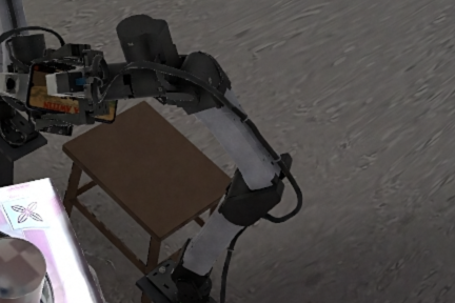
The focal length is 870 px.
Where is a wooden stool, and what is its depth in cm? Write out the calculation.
Position in the image: (122, 163)
Edge pixels: (97, 228), (181, 133)
Size in pixels = √((181 - 97)² + (228 - 133)²) = 127 px
Actual size ≈ 31.5 cm
Depth = focal length · actual size / size in pixels = 870 · 31.5 / 127 = 215.8 cm
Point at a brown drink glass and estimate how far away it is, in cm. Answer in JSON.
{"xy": [10, 273], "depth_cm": 119.2}
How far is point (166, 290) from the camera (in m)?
1.766
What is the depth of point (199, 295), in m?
1.683
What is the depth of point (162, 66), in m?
1.218
